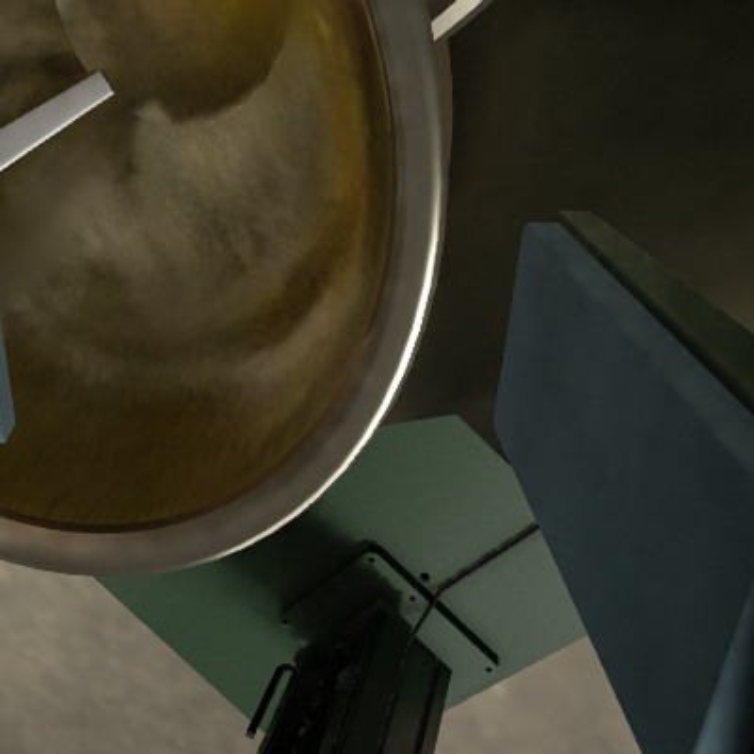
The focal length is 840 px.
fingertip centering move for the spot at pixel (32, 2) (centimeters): 6.4 left, then 1.9 up
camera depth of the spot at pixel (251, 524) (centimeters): 19.5
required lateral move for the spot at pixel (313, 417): right
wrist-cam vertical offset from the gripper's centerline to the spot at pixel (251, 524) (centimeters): 8.6 down
